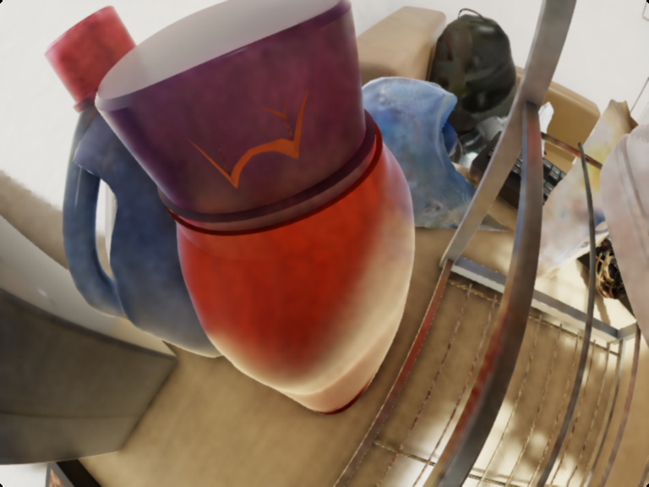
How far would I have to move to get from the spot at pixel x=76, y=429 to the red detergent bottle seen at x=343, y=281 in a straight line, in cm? 32.1
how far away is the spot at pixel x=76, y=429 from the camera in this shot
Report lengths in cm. 15.5
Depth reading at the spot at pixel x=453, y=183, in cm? 29.2
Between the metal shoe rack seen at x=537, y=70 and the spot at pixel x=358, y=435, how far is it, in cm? 32.2
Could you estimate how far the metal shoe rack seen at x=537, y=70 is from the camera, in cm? 9.2
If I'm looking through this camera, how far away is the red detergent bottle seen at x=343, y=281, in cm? 8.8
